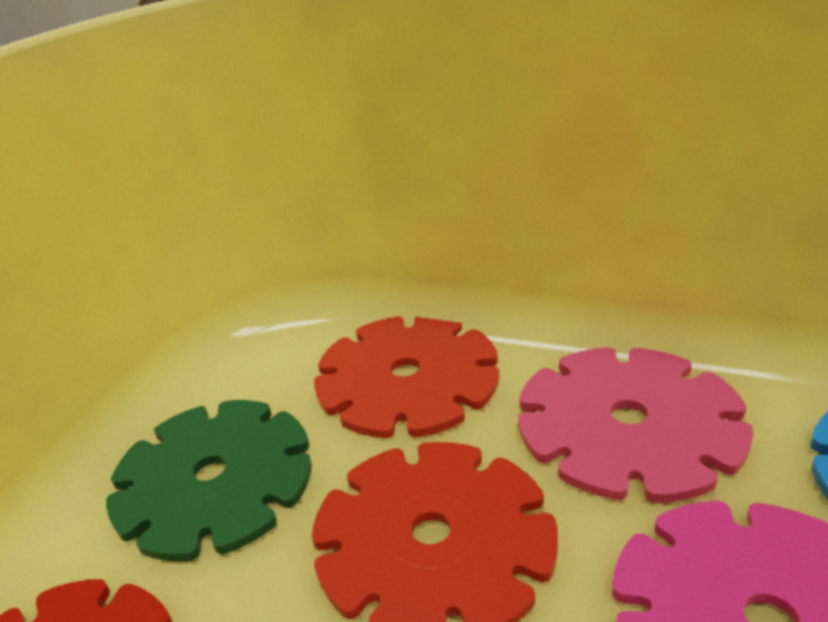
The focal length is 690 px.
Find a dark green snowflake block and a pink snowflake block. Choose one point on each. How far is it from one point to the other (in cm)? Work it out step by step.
Dark green snowflake block: at (248, 481), depth ≈ 10.8 cm
Pink snowflake block: at (705, 411), depth ≈ 10.4 cm
Difference across the image ≈ 7.0 cm
Depth difference = 10.8 − 10.4 = 0.4 cm
Straight-line distance = √(difference across the image² + depth difference²) = √(7.0² + 0.4²) = 7.0 cm
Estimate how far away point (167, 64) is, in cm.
12.2
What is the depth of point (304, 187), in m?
0.136
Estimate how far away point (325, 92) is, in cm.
12.6
